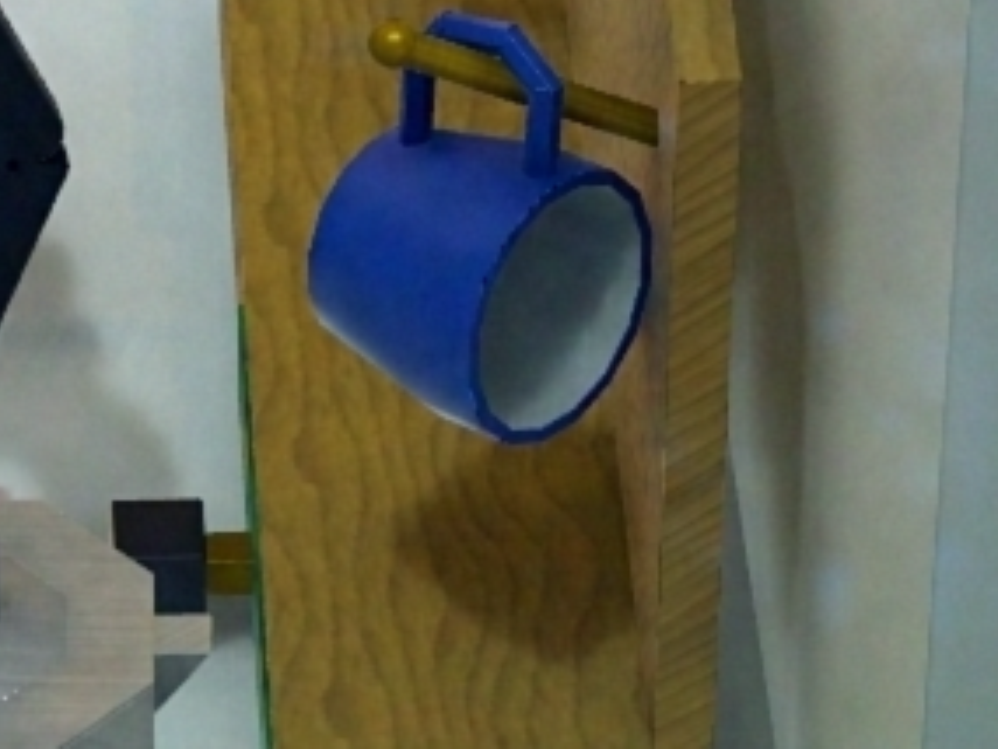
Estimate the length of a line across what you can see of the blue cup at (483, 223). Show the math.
Real span ≈ 5.3 cm
Opposite edges: (359, 150), (640, 316)
Apparent span = sqrt((640 - 359)^2 + (316 - 150)^2) = 326 px
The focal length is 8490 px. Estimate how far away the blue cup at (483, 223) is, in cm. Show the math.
Depth = focal length * real span / apparent span = 8490 * 5.3 / 326 = 138.0 cm
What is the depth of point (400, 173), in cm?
135.1
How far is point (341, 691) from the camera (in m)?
1.407
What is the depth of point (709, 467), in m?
1.354
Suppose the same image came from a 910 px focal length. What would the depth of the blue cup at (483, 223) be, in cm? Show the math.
Depth = focal length * real span / apparent span = 910 * 5.3 / 326 = 14.8 cm
